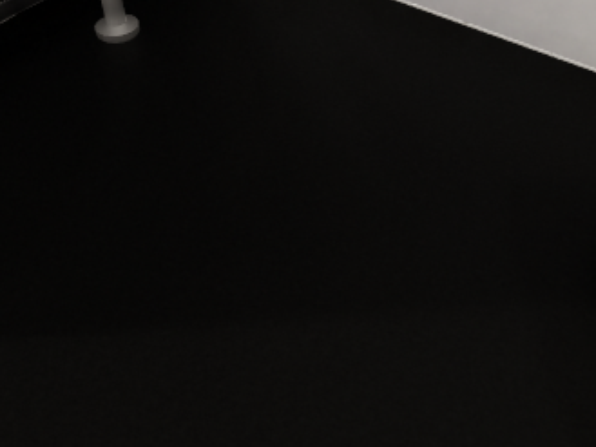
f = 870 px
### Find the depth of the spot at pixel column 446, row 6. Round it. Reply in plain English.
Looks like 71cm.

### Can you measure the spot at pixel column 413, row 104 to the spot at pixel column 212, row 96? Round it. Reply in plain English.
Around 14cm, point to point.

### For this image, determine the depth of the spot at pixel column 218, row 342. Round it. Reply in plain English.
The spot at pixel column 218, row 342 sits about 47cm away.

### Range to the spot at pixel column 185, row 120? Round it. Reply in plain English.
Around 62cm.

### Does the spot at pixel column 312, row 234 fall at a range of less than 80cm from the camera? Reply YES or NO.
YES

